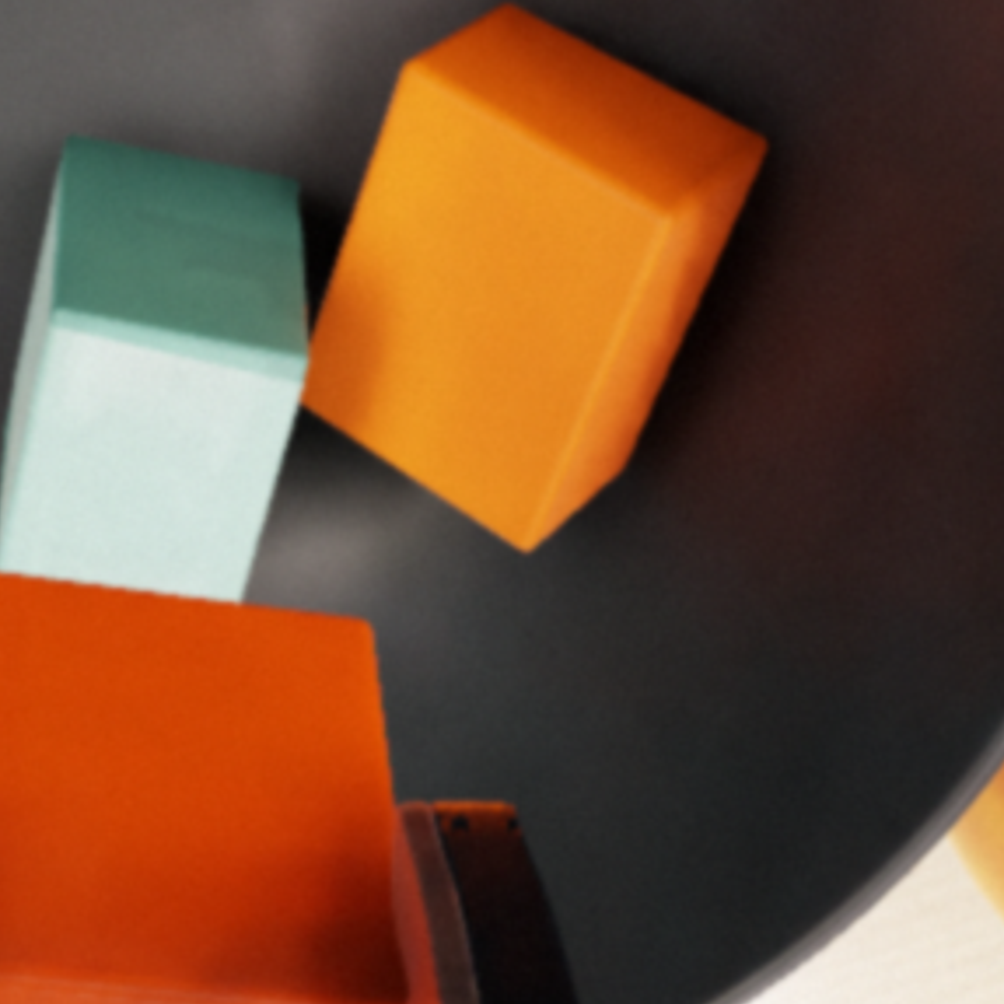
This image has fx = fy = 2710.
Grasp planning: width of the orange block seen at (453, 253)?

0.032 m

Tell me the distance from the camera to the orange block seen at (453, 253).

0.235 m

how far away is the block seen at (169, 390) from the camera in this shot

0.230 m

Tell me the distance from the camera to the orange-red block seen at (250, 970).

0.157 m

